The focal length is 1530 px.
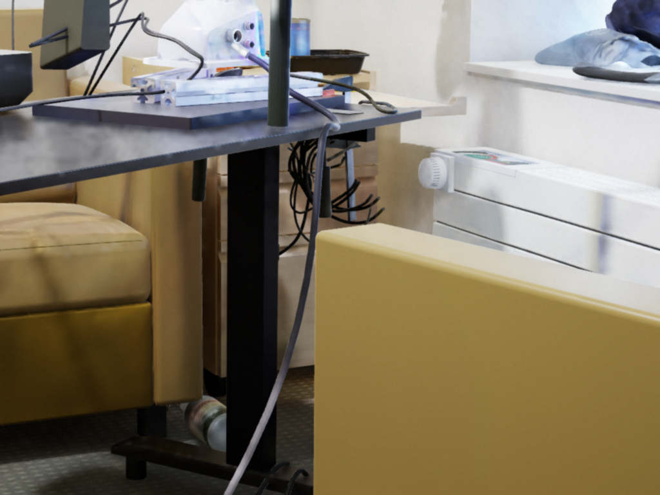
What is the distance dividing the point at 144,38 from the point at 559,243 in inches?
54.98

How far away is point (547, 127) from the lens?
297.3 centimetres

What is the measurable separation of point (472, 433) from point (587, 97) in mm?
1366

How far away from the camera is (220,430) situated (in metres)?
3.087

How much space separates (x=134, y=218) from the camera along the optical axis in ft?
10.311

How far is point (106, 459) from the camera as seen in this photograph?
306.3 centimetres

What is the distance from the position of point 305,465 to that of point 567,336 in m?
1.630

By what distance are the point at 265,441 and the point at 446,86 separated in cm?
95.7

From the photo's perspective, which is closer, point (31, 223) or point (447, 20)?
point (31, 223)

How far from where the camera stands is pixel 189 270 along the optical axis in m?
3.087

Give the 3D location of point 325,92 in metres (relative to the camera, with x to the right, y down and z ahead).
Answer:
(-0.007, -0.267, 2.637)

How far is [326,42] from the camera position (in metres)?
3.835

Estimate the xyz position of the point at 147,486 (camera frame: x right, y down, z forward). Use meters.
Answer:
(-0.348, 0.455, 2.915)

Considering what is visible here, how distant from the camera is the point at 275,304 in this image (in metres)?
2.752

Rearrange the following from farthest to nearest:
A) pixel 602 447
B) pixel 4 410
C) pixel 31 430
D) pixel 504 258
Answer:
pixel 31 430, pixel 4 410, pixel 504 258, pixel 602 447

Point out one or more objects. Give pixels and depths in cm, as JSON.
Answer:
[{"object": "blue-grey cap", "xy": [604, 47], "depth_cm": 308.7}]

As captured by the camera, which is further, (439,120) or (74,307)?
(439,120)

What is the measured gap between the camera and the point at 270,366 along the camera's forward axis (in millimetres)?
2761
